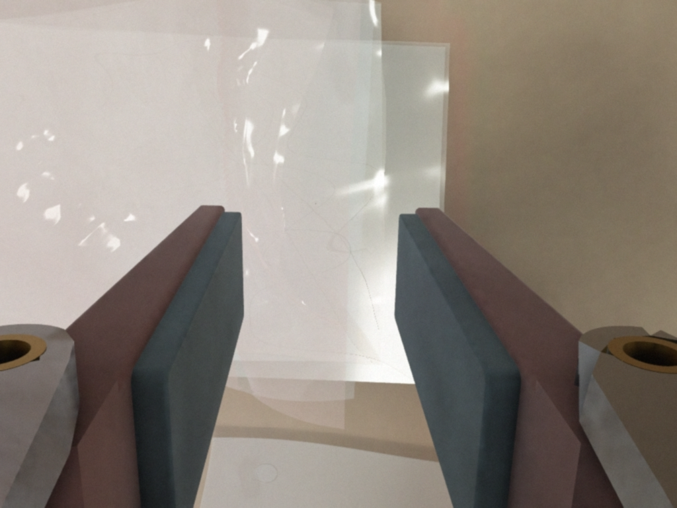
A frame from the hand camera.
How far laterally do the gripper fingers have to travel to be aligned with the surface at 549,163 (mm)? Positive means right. 61
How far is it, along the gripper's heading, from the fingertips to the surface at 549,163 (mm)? 60
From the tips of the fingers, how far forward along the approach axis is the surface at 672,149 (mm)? 54
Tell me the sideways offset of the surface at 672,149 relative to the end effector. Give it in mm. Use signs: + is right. 89
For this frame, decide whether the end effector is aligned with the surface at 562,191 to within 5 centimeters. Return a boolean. false
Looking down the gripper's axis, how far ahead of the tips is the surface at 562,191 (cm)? 6.0
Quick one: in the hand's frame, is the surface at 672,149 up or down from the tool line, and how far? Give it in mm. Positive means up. 13
